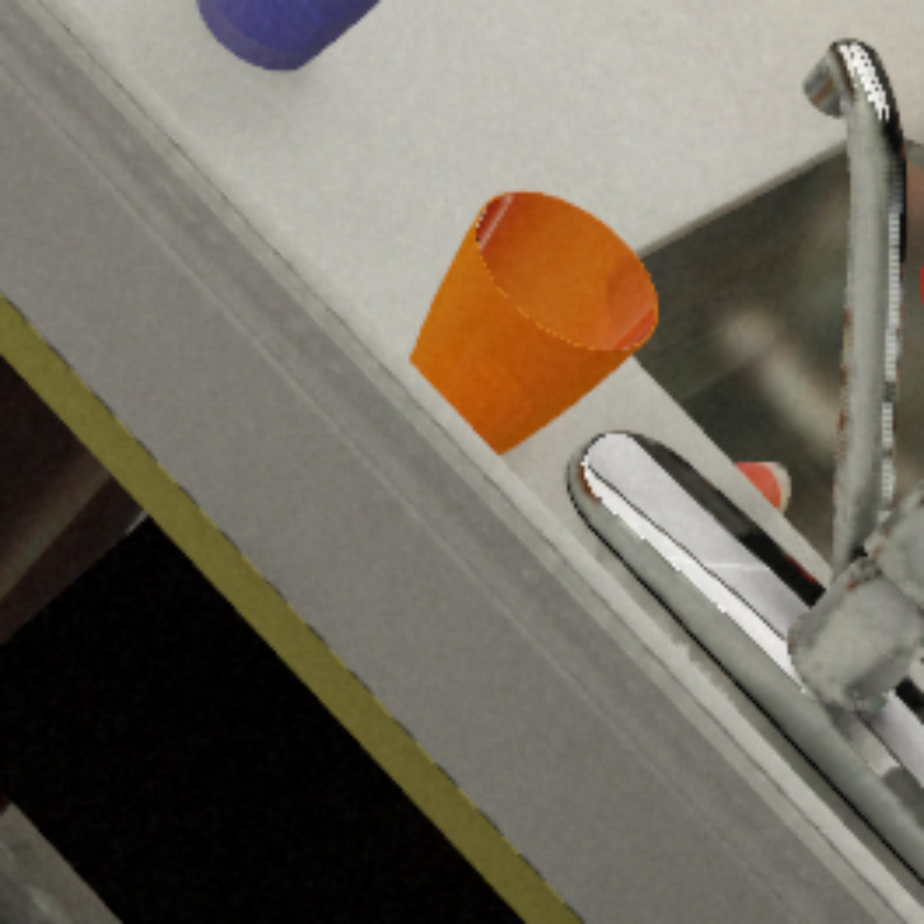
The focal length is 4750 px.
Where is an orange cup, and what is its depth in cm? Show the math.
Position in the image: (526, 292)
Edges: (458, 245), (598, 384)
Size in pixels = √((598 - 458)² + (384 - 245)²) = 197 px
Physical size ≈ 7.1 cm
Distance from the camera = focal length × physical size / size in pixels = 4750 × 7.1 / 197 = 171.2 cm
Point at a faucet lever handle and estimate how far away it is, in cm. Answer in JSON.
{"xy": [922, 551], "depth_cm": 172.0}
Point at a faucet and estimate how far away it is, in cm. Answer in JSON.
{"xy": [876, 635], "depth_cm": 172.7}
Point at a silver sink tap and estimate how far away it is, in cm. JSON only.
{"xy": [873, 393], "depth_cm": 176.5}
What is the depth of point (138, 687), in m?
2.151
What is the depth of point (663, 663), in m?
1.588
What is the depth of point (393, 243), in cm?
181.1
